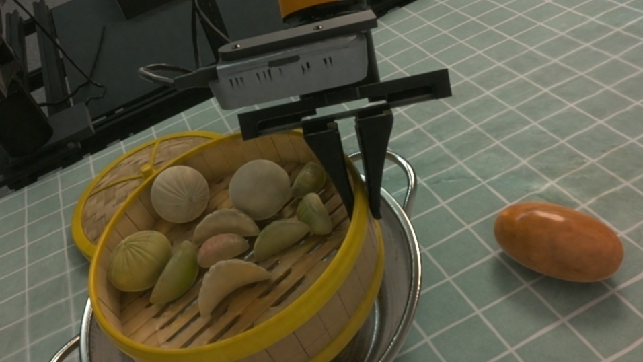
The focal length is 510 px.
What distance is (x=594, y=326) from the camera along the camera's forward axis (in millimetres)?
393

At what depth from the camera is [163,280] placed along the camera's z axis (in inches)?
14.72

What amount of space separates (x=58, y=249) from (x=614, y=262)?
56.5 centimetres

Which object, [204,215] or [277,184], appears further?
[204,215]

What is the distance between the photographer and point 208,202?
46.4cm

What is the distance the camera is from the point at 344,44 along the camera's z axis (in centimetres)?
26.8

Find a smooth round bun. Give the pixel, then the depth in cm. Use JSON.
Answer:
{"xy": [263, 195], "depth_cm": 39.5}

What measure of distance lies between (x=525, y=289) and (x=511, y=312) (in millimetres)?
25

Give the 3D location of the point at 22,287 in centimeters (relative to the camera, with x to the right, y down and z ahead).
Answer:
(-33.5, 11.9, 55.8)

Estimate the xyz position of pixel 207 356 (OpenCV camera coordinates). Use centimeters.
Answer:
(-6.8, 10.4, 30.1)

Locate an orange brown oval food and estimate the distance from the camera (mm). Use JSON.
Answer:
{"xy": [576, 244], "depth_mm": 389}

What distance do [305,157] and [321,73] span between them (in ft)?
0.602

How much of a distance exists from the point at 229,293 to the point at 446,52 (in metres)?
0.483

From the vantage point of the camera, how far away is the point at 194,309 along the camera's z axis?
0.376 meters

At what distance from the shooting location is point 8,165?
0.702 meters

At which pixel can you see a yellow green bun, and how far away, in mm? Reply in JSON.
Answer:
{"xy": [138, 248], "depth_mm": 387}

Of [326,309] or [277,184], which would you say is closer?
[326,309]

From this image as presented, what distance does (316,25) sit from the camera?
282 millimetres

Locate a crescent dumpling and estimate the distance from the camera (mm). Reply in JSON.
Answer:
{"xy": [238, 276], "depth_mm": 364}

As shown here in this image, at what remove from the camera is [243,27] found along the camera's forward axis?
956mm

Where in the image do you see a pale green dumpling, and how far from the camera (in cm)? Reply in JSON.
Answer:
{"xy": [305, 185], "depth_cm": 41.8}

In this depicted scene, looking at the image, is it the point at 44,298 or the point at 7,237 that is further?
the point at 7,237

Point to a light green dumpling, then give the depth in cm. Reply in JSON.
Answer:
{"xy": [315, 214], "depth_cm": 38.5}
